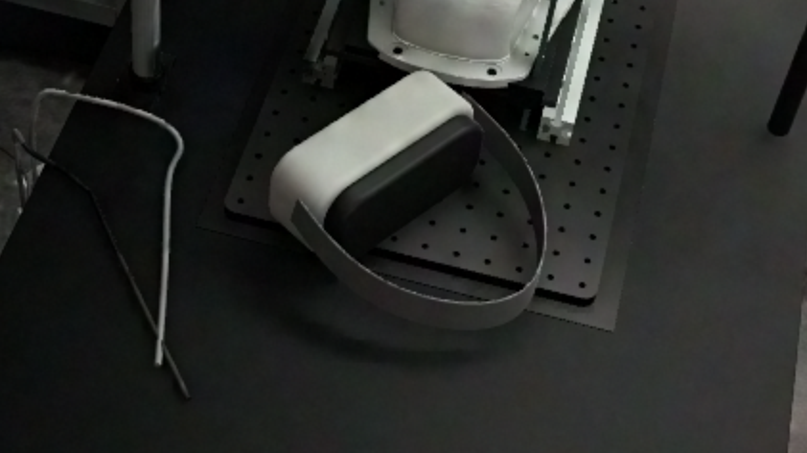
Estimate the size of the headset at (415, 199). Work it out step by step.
True size ~ 20.4 cm
Edges: (336, 121), (524, 308)
Size in the image = sqrt((524 - 336)**2 + (308 - 121)**2) = 265 px
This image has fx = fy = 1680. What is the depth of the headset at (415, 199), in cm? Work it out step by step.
Depth = focal length * true size / size in the image = 1680 * 20.4 / 265 = 129.3 cm
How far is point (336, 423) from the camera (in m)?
1.239
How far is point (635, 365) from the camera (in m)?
1.290
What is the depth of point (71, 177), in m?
1.359
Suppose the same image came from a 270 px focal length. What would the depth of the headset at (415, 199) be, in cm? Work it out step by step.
Depth = focal length * true size / size in the image = 270 * 20.4 / 265 = 20.8 cm
